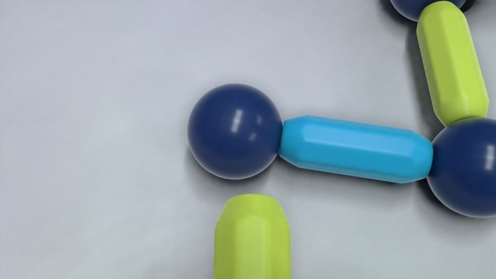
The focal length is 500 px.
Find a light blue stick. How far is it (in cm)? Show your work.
Position in the image: (303, 146)
Endpoints: (281, 138), (432, 160)
Apparent size = √((432 − 281)² + (160 − 138)²) = 153 px
Actual size ≈ 5.2 cm
Distance from the camera = focal length × actual size ÷ apparent size = 500 × 5.2 ÷ 153 = 17.0 cm
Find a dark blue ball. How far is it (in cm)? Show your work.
Position in the image: (238, 126)
Endpoints: (227, 178), (241, 83)
Apparent size = √((241 − 227)² + (178 − 83)²) = 96 px
Actual size ≈ 3.4 cm
Distance from the camera = focal length × actual size ÷ apparent size = 500 × 3.4 ÷ 96 = 17.7 cm
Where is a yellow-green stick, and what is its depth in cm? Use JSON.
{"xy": [447, 85], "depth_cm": 18.3}
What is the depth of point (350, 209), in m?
0.19
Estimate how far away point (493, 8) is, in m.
0.23
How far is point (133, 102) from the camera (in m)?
0.21
